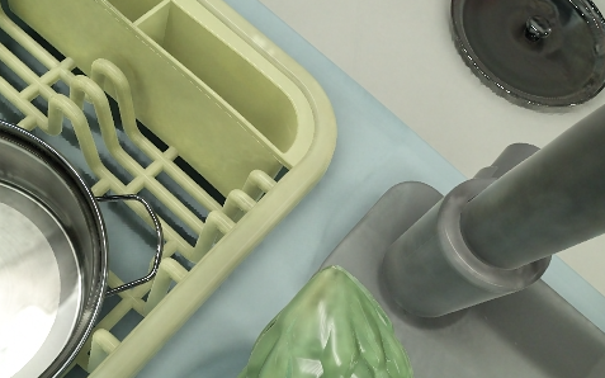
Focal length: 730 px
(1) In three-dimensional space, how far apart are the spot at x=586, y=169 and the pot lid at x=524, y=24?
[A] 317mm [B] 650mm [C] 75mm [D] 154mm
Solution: A
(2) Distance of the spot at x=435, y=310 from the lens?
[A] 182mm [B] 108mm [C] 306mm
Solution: A
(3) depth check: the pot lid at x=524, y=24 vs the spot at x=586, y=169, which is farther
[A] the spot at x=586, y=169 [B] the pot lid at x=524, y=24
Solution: B
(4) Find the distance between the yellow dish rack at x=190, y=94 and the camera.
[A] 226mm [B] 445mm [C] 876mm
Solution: A
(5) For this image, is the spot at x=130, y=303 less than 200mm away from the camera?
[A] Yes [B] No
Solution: B
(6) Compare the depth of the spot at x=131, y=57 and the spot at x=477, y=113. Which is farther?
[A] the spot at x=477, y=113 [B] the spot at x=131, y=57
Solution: A
